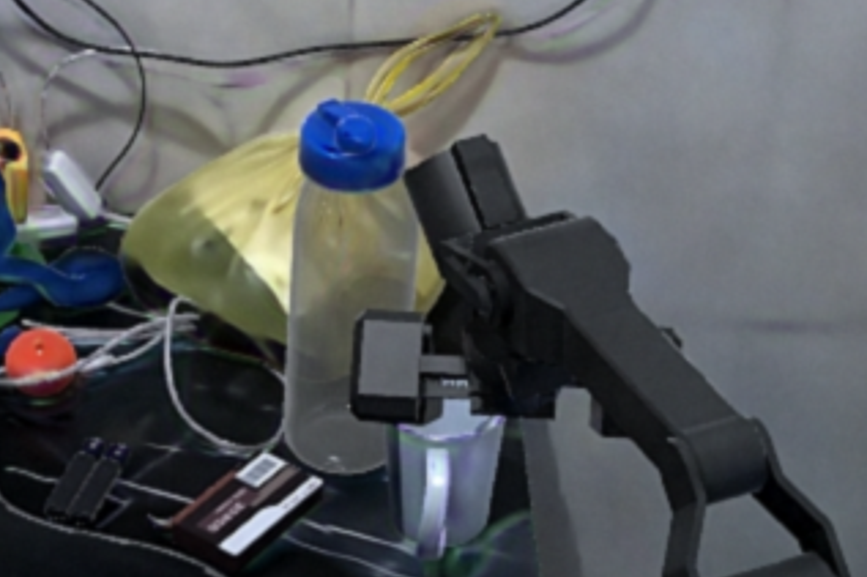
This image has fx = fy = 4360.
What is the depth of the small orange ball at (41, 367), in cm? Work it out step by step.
Physical size ~ 4.5 cm
Edge pixels: (41, 328), (41, 396)
Size in the image = 396 - 328 = 68 px
Depth = focal length * physical size / size in the image = 4360 * 4.5 / 68 = 288.5 cm
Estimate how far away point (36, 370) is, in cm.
286.5
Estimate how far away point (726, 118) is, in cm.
303.9
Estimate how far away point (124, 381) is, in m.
2.910
